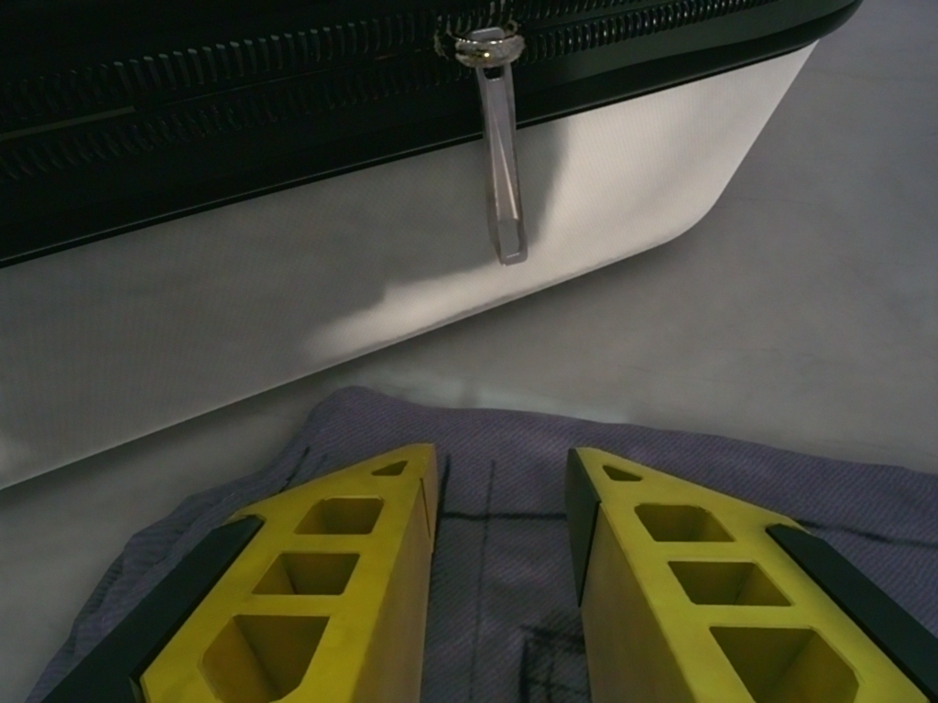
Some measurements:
pixel x=901, y=109 distance from lens = 259mm
pixel x=332, y=177 separation from fingertips = 64mm
sideways move to pixel x=790, y=308 = right 112mm
remaining stroke from the gripper tips to pixel x=790, y=308 = 97mm
L/R of pixel x=901, y=109 w.r.t. gripper = right
